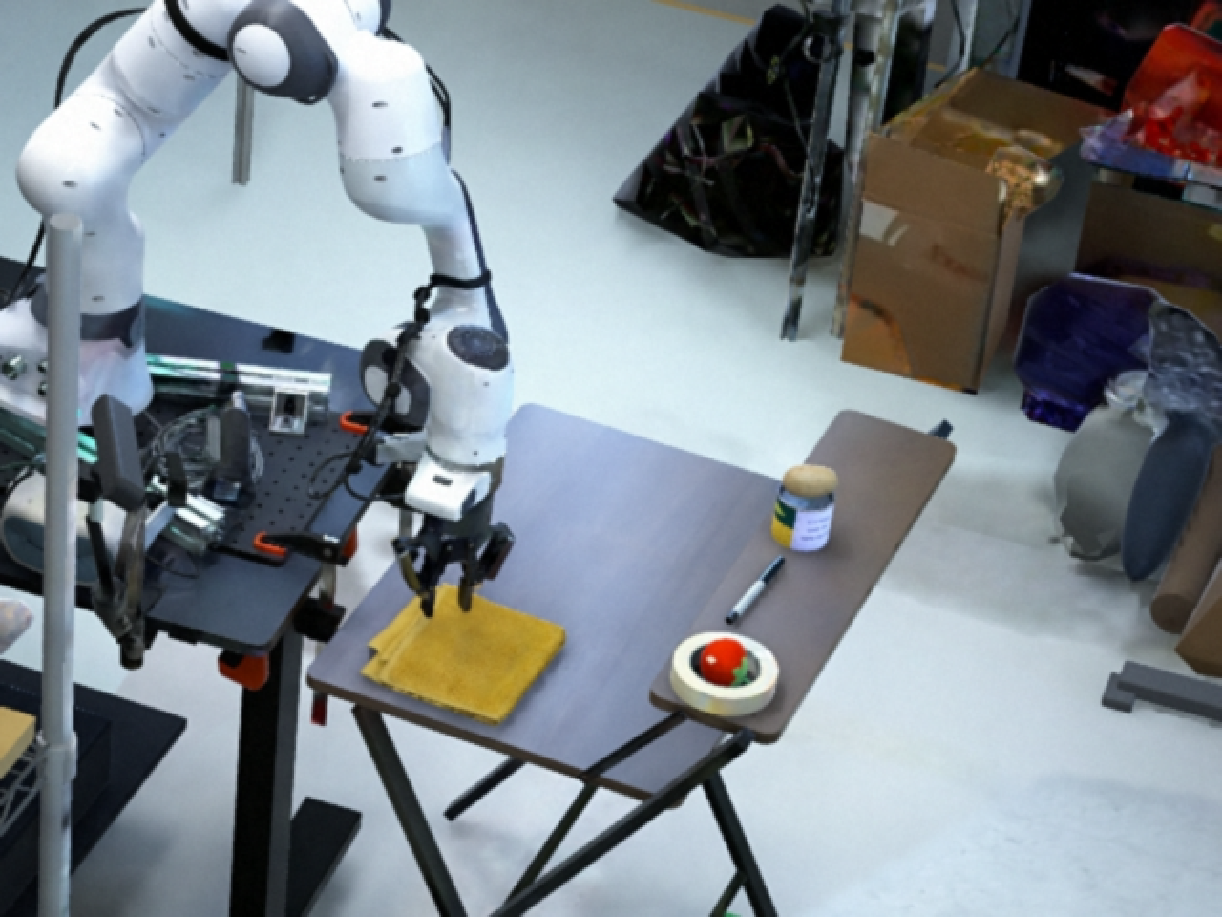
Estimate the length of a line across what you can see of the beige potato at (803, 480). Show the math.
Real size ≈ 6.1 cm
Edge pixels: (783, 478), (838, 484)
Size in the image = sqrt((838 - 783)^2 + (484 - 478)^2) = 55 px
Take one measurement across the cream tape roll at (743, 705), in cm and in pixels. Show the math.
Real size ≈ 11.0 cm
Edge pixels: (672, 663), (774, 684)
Size in the image = sqrt((774 - 672)^2 + (684 - 663)^2) = 104 px
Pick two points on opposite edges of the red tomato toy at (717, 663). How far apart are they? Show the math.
Real size ≈ 4.8 cm
Edge pixels: (701, 666), (746, 660)
Size in the image = sqrt((746 - 701)^2 + (666 - 660)^2) = 45 px
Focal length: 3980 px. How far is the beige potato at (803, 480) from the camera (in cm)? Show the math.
Distance from the camera = focal length * real size / size in the image = 3980 * 6.1 / 55 = 441.4 cm
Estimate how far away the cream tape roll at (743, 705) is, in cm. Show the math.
Distance from the camera = focal length * real size / size in the image = 3980 * 11.0 / 104 = 421.0 cm
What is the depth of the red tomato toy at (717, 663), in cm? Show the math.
Distance from the camera = focal length * real size / size in the image = 3980 * 4.8 / 45 = 424.5 cm
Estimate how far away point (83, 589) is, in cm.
436.6
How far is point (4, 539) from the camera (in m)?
4.38
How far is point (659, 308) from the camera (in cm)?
637.8
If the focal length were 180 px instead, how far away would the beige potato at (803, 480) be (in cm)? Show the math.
Distance from the camera = focal length * real size / size in the image = 180 * 6.1 / 55 = 20.0 cm
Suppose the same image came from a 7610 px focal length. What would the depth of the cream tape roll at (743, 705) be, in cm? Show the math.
Distance from the camera = focal length * real size / size in the image = 7610 * 11.0 / 104 = 804.9 cm
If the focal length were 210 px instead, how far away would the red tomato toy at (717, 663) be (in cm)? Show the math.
Distance from the camera = focal length * real size / size in the image = 210 * 4.8 / 45 = 22.4 cm
